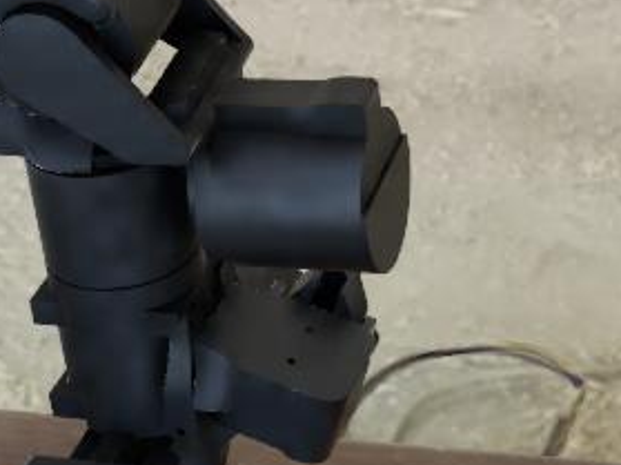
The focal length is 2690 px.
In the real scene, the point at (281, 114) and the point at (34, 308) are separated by 4.9 inches, point to point.
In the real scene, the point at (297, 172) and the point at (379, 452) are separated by 16.7 inches, point to point.
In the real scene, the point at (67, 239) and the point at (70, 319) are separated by 1.4 inches, point to point.
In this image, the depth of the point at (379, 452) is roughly 51.1 inches.
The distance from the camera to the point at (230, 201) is 35.5 inches.
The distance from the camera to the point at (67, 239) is 36.6 inches.
